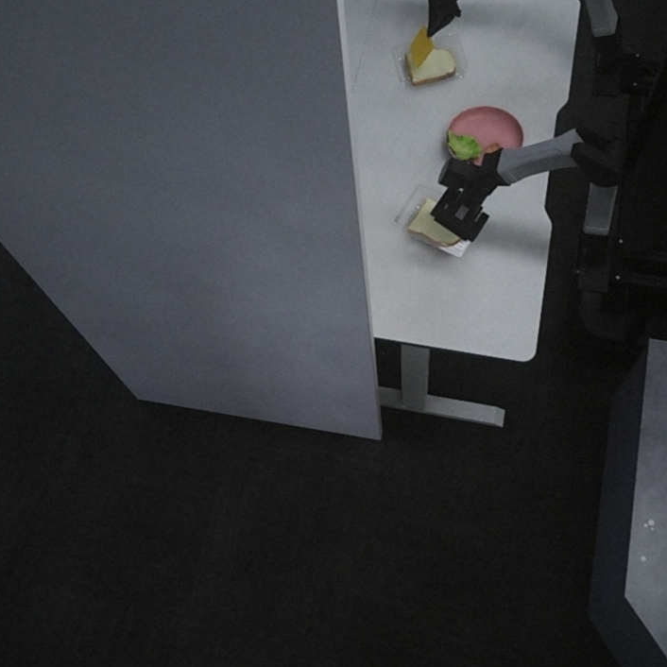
Question: the depth at the green lettuce leaf near (464, 145)?
Answer: Approx. 221cm.

Question: Is the spot at (607, 355) nearer than 100cm to the camera or not?
Answer: No.

Question: If you measured from the camera, would the yellow cheese slice near (419, 50) or the spot at (80, 153) be closer?
Answer: The spot at (80, 153).

Question: Distance between the yellow cheese slice near (419, 50) and the green lettuce leaf near (464, 145) please
Answer: Approx. 30cm.

Question: What's the distance from my viewpoint to the spot at (453, 290)?
Answer: Approx. 204cm.

Question: Using depth, how far is the spot at (607, 355) from the spot at (547, 630)?
Answer: Approx. 87cm.

Question: Who is nearer to the camera, the spot at (330, 371) or the spot at (366, 540)?
Answer: The spot at (330, 371).

